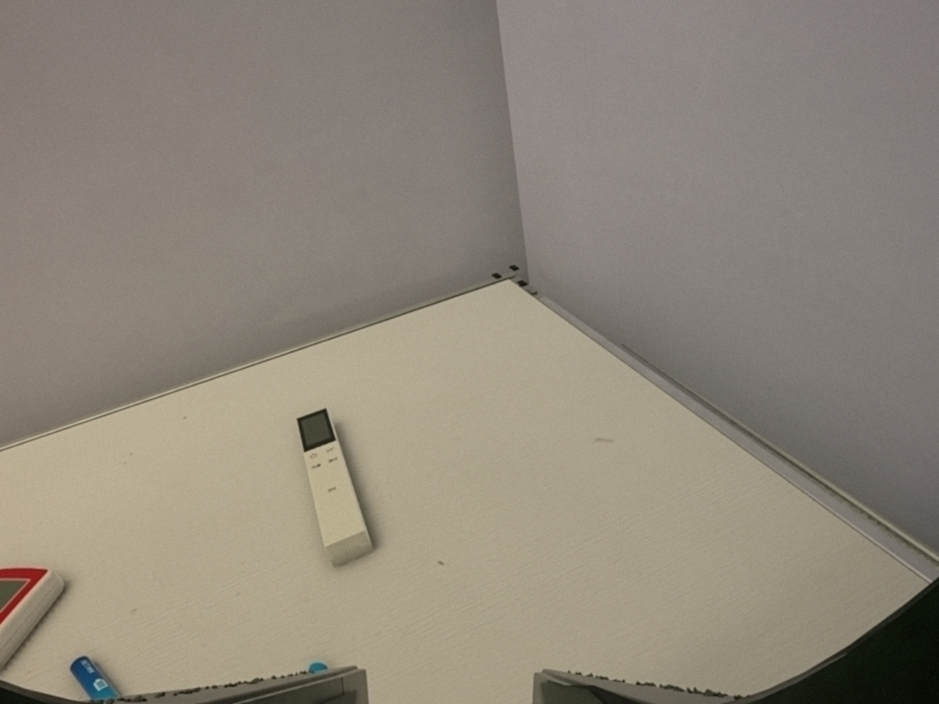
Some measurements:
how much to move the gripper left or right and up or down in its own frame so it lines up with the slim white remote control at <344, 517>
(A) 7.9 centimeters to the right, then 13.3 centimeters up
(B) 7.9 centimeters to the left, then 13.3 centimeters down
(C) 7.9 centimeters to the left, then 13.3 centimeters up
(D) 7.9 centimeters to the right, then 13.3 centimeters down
B
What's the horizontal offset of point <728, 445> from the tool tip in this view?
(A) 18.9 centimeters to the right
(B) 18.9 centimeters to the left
A
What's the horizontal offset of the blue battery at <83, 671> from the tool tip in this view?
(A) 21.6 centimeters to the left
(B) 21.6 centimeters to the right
A
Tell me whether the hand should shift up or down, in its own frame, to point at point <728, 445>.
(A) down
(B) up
A
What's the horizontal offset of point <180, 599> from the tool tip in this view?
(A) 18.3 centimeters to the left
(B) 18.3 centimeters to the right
A
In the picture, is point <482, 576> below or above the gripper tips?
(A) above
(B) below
A
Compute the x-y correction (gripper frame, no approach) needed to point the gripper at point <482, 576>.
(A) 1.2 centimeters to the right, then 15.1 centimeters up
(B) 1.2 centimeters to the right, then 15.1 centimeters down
B
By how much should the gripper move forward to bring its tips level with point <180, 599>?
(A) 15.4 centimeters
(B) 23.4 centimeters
B
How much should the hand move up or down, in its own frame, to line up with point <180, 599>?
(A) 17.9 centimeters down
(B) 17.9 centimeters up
A
